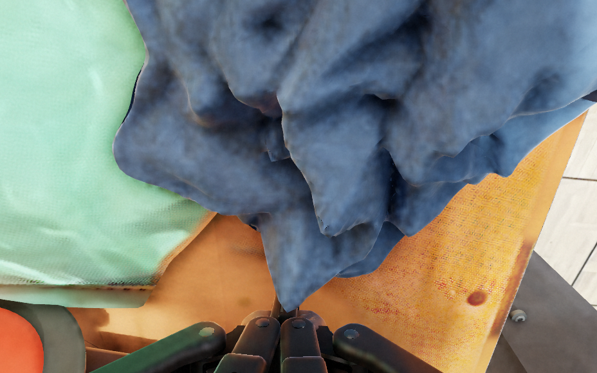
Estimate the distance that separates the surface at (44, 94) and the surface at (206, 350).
105 millimetres
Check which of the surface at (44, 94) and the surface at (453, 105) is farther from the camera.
the surface at (44, 94)
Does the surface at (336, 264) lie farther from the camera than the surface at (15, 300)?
no
